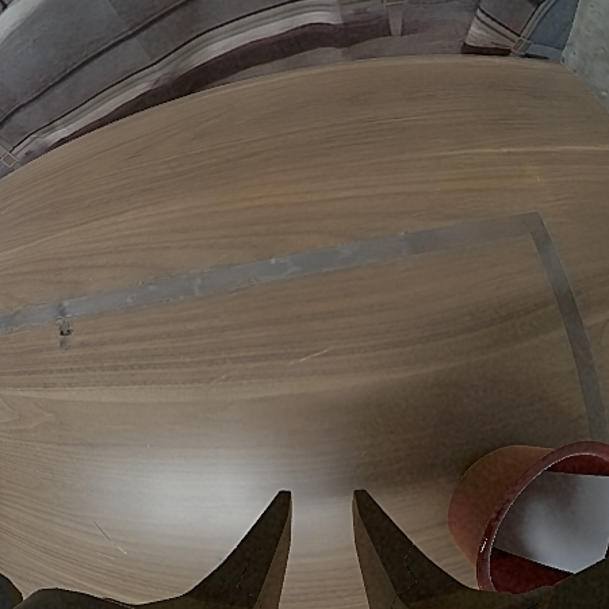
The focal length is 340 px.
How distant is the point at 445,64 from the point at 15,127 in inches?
23.43

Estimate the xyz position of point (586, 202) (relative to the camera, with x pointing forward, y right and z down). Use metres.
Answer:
(0.220, 0.259, -0.085)

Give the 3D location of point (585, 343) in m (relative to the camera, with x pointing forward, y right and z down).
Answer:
(0.187, 0.207, 0.036)

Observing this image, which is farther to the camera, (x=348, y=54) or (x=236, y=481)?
(x=348, y=54)

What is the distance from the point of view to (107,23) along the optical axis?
213mm

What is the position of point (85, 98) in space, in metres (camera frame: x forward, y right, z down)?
(0.297, -0.277, -0.246)

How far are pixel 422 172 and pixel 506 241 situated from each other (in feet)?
0.30

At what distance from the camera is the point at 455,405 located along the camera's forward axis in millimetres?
194

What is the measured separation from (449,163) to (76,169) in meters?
0.42

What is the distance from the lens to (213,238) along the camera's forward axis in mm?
260

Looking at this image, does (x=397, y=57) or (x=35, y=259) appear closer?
(x=35, y=259)

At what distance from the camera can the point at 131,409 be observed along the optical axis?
0.22 metres

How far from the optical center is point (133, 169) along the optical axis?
1.006ft

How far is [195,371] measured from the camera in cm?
22.7

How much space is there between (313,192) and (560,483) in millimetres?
267

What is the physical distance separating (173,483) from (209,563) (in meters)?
0.06

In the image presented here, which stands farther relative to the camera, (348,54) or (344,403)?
(348,54)

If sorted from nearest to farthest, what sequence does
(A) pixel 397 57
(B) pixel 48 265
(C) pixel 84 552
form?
(C) pixel 84 552
(B) pixel 48 265
(A) pixel 397 57

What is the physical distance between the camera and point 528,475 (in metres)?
0.11

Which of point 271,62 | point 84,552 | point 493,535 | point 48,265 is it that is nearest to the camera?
point 493,535

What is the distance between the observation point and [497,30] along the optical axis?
254 millimetres

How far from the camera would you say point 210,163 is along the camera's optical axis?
0.29 metres

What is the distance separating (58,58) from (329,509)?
0.49m
